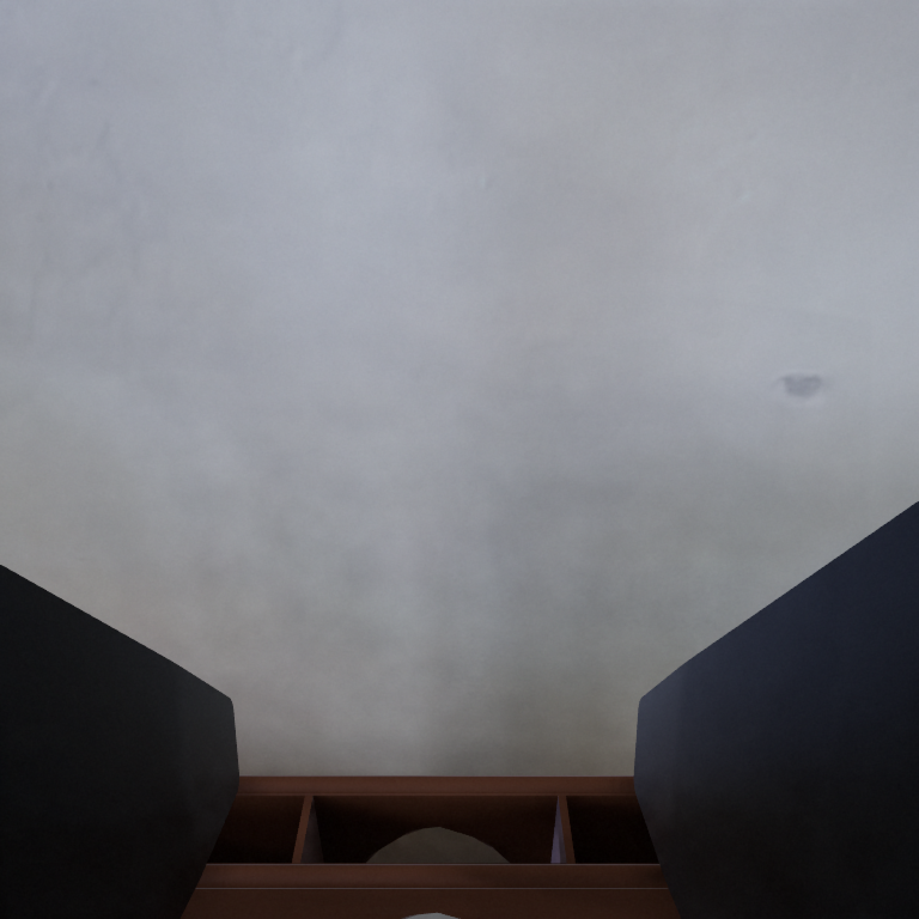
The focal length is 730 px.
fingertip distance (the surface at (x=250, y=825)):
3.7 cm
the surface at (x=497, y=816) forward distance from tips along the gripper's axis:
1.2 cm
lateral move to align with the surface at (x=497, y=816):
right 0.8 cm
up-down alignment to the surface at (x=497, y=816), tool frame:
down 2.1 cm
the surface at (x=614, y=786) lateral displacement from the gripper axis:
right 2.3 cm
fingertip plane to the surface at (x=614, y=786):
1.1 cm
gripper-frame up/down to the surface at (x=614, y=786):
down 1.5 cm
